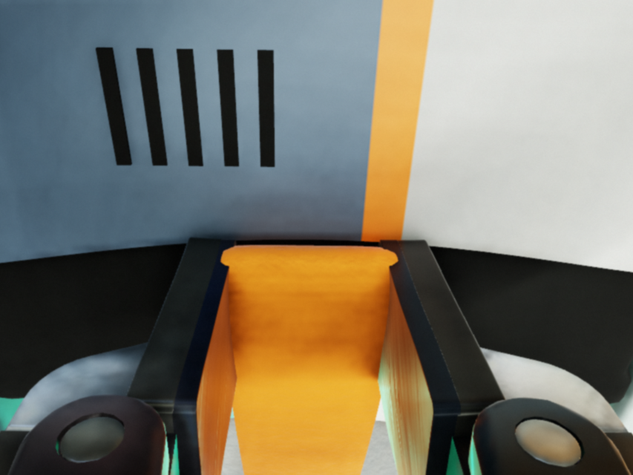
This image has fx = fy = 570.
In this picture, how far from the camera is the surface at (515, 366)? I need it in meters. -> 0.065
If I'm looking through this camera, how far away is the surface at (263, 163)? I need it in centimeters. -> 7.9
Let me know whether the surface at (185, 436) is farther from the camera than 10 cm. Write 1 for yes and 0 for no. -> 0
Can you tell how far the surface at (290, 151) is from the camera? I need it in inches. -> 3.1
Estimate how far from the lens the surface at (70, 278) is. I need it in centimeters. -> 9.4
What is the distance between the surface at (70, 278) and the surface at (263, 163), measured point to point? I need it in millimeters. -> 41
